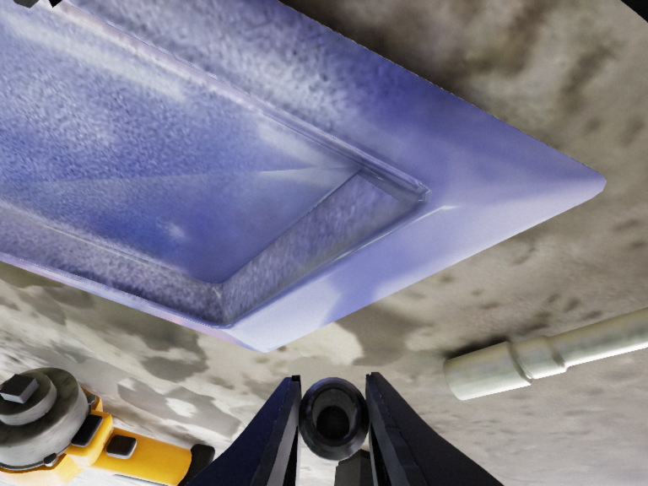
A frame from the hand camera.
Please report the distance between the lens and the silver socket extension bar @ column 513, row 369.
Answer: Around 13.0 centimetres
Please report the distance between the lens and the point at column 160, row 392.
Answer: Around 26.8 centimetres
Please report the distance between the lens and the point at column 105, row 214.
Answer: Around 11.8 centimetres
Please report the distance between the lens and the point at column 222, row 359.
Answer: Around 20.6 centimetres
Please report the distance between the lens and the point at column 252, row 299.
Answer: Around 11.9 centimetres
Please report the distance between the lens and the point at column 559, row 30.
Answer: Around 7.0 centimetres
